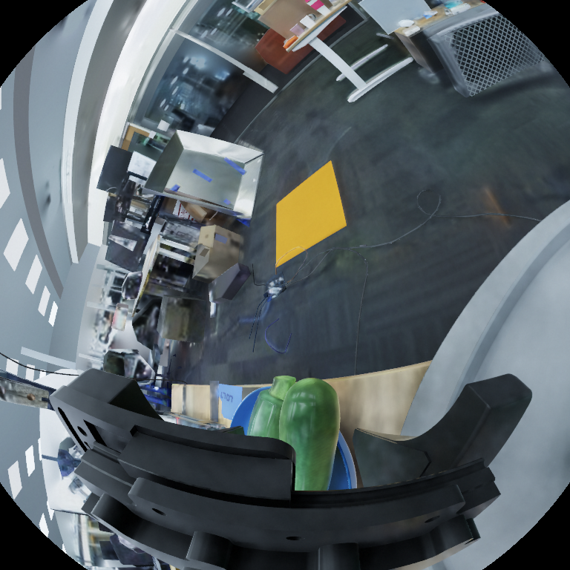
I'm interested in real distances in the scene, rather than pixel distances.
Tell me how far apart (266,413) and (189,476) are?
6.43 inches

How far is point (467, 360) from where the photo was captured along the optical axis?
4.28 inches

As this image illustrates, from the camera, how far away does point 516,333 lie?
0.092m

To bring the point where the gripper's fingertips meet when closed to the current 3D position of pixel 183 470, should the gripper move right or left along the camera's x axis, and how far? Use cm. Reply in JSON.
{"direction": "left", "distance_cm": 2.5}

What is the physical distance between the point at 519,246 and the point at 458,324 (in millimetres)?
64

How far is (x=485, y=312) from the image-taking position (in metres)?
0.107

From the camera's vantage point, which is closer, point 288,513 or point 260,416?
point 288,513

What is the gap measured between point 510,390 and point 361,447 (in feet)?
0.334

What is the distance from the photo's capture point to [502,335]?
0.099 metres

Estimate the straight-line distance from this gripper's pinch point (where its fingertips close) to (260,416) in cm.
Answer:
4.9

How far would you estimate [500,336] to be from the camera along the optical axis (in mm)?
100

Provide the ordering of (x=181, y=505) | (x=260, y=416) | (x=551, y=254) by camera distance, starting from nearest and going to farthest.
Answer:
(x=181, y=505) < (x=551, y=254) < (x=260, y=416)

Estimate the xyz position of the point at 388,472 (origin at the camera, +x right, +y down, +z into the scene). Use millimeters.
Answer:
(43, 79, 72)

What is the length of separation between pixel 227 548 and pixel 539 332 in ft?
0.550

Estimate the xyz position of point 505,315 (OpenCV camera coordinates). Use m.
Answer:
(0.132, 0.018, 0.099)

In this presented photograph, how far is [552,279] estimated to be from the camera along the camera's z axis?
0.077 meters

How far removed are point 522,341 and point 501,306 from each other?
2.7cm

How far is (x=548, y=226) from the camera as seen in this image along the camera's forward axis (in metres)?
0.077

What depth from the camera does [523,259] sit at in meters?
0.091

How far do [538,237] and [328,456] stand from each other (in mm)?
194

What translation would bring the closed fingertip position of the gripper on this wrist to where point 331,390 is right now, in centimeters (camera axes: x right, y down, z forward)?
(2.0, -3.2, 0.3)

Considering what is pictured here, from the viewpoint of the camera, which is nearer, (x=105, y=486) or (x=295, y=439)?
(x=105, y=486)

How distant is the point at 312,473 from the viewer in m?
0.125

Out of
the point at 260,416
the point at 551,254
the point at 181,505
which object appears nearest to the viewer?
the point at 181,505

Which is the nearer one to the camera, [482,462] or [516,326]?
[482,462]

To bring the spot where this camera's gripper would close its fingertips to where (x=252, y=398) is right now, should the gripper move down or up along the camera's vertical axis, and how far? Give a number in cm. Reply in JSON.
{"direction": "down", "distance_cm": 3.0}

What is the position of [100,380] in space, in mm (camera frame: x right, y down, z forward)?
(-46, 24, 44)
